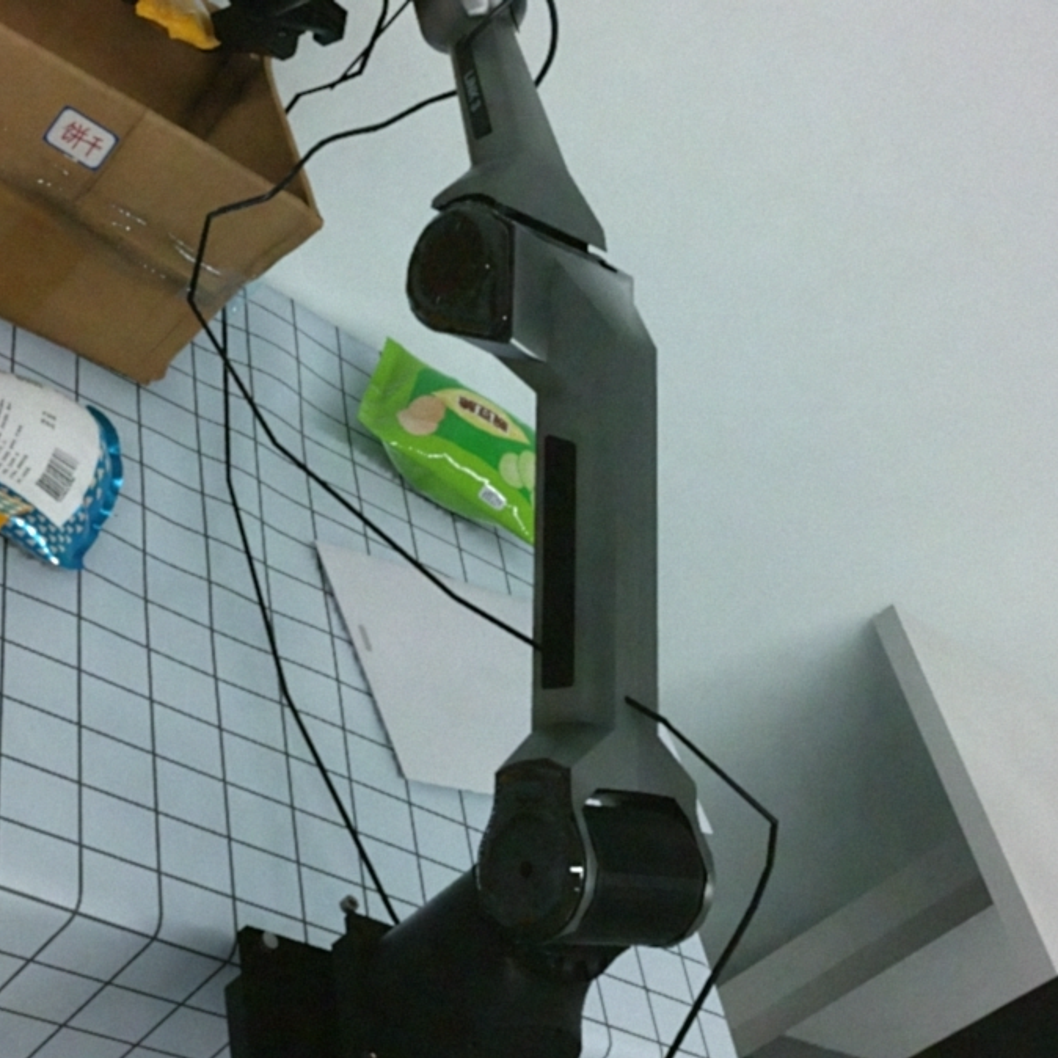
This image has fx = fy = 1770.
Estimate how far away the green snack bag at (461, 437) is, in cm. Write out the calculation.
Actual size ≈ 9.1 cm
Opposite edges: (426, 495), (487, 397)
Apparent size = √((487 − 426)² + (495 − 397)²) = 115 px
Depth = focal length × actual size ÷ apparent size = 1770 × 9.1 ÷ 115 = 140.1 cm
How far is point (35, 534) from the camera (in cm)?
99.3
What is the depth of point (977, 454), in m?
1.69
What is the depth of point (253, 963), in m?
0.82
